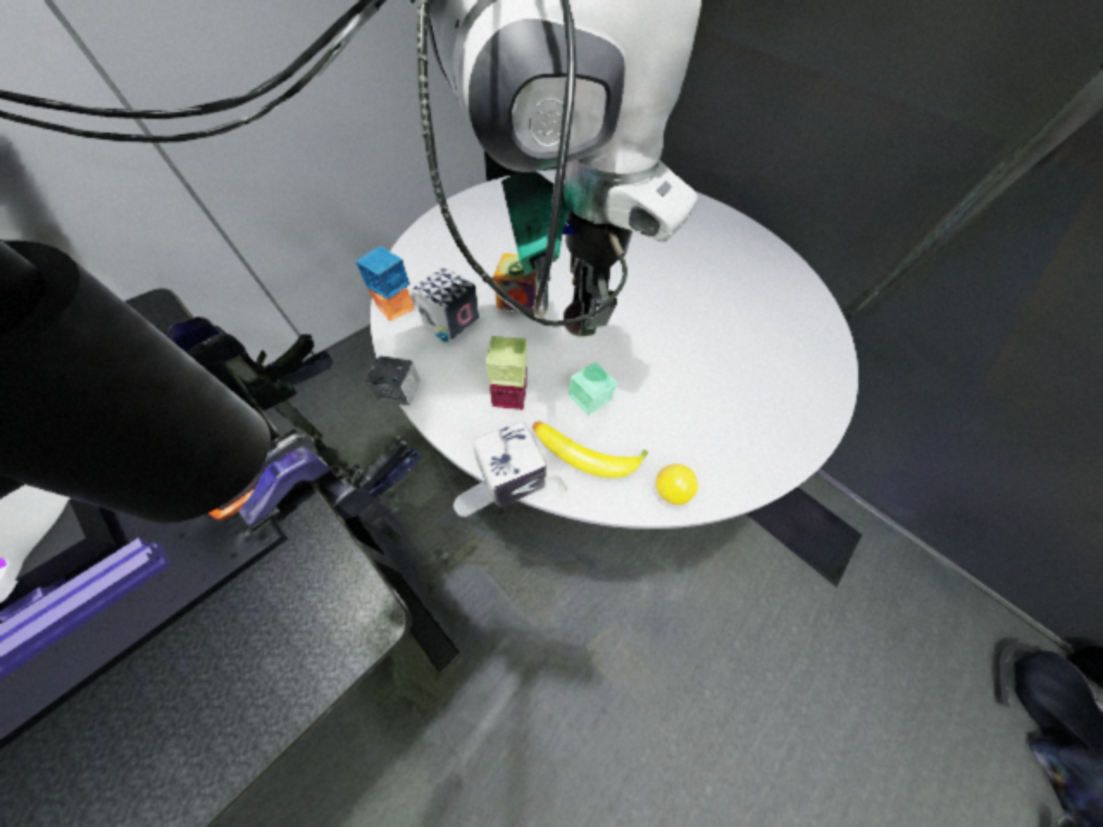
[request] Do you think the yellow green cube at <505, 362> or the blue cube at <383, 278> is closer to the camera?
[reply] the yellow green cube
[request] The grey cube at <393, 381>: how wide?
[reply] 0.078m
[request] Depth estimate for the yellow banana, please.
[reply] 0.540m
